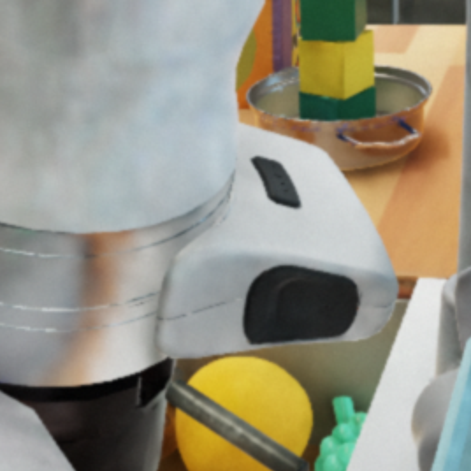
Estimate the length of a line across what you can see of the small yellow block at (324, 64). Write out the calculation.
Actual size ~ 4.0 cm
Edges: (299, 64), (373, 64)
Size in pixels = 373 - 299 = 74 px
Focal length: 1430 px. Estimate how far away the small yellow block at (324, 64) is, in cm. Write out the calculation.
Depth = focal length * actual size / size in pixels = 1430 * 4.0 / 74 = 77.3 cm
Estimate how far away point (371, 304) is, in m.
0.366
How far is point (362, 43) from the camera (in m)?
0.748
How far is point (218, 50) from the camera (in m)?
0.301
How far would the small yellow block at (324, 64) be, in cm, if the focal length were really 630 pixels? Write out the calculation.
Depth = focal length * actual size / size in pixels = 630 * 4.0 / 74 = 34.1 cm
